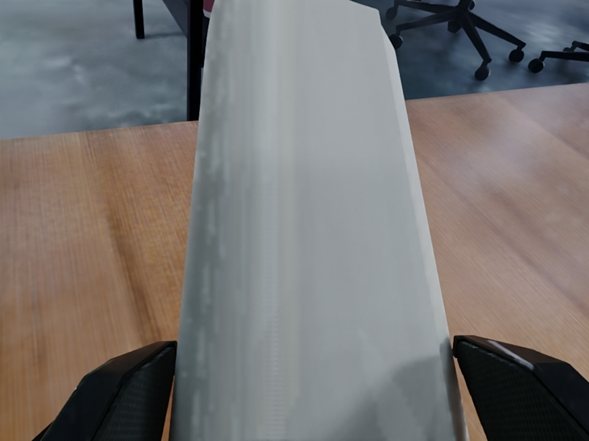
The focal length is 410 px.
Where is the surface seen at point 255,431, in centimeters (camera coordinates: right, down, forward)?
(-0.6, 3.5, 6.9)

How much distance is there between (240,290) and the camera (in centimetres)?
8.0

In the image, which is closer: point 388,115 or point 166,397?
point 166,397

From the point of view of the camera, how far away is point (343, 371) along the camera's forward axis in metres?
0.078

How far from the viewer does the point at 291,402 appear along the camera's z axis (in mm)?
72

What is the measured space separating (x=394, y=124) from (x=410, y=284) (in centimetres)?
4.6

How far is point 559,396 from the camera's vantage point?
0.213 feet

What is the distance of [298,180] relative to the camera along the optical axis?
9.3cm

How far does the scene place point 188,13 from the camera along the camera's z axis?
1.227 m

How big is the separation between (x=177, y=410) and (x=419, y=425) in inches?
1.83

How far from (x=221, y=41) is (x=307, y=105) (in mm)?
33

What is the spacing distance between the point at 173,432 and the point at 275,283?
3.4 centimetres

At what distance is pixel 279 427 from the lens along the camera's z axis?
0.229 feet

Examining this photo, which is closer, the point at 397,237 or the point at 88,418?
the point at 88,418

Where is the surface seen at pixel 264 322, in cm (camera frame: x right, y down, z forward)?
(-0.6, 1.9, 7.7)

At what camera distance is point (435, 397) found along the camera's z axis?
83 mm
